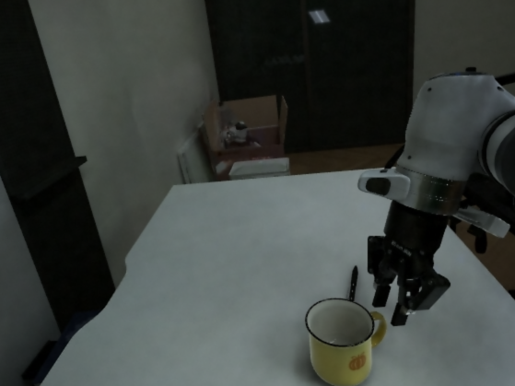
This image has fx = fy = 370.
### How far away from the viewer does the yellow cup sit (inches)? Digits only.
23.3

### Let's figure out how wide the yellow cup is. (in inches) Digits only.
3.8

